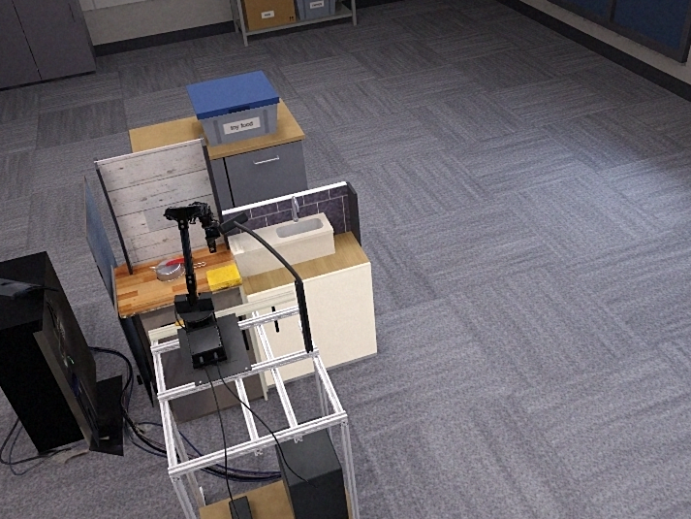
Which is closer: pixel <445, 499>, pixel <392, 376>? Pixel <445, 499>
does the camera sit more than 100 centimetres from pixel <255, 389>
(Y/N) Y
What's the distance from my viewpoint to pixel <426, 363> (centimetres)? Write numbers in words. Two hundred sixty-five centimetres
